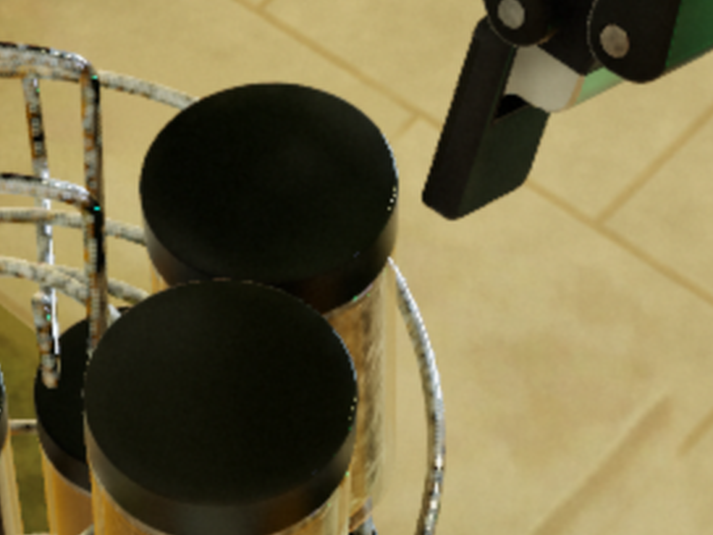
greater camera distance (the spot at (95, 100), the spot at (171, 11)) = the spot at (171, 11)
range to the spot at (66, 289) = 53 cm
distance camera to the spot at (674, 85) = 197 cm
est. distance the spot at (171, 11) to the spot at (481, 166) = 158 cm
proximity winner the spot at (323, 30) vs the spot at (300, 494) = the spot at (300, 494)
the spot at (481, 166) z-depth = 45 cm
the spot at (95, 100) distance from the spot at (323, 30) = 154 cm
